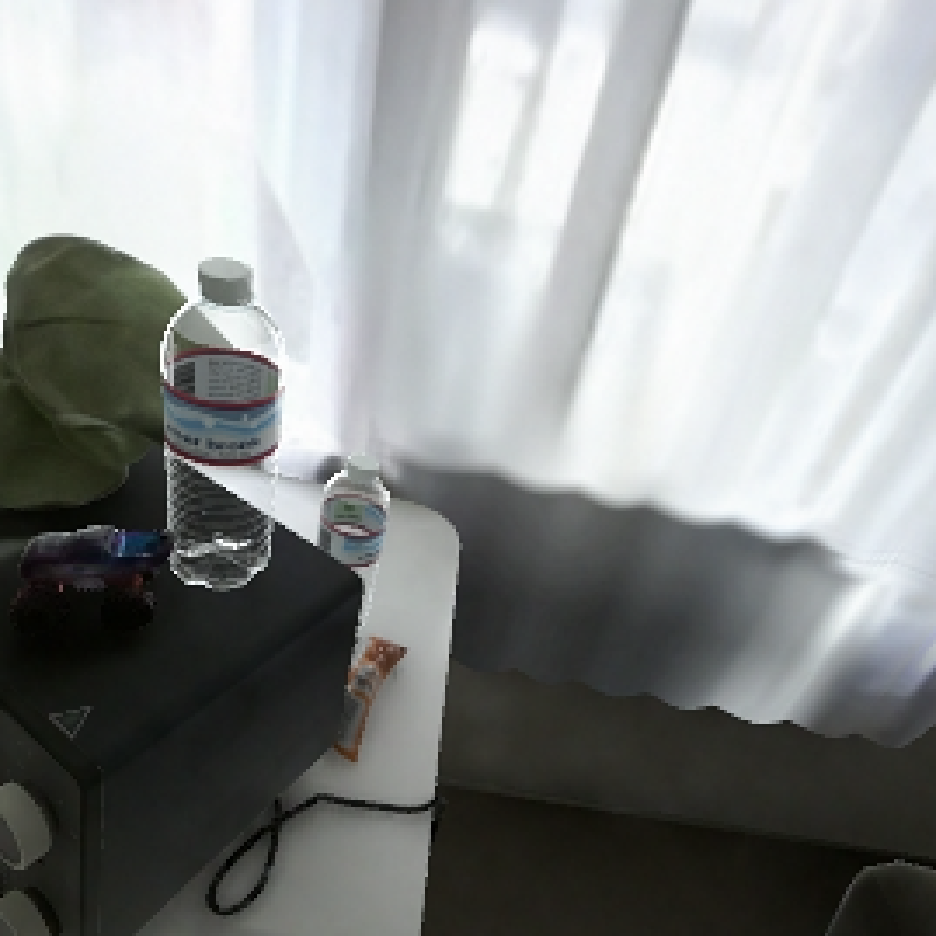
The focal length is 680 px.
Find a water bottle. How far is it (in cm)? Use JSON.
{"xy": [245, 342], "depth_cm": 34.0}
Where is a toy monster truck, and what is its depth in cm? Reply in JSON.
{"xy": [33, 614], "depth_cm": 36.6}
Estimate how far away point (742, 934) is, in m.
1.29
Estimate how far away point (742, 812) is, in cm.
143.7
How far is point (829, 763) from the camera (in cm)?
133.7
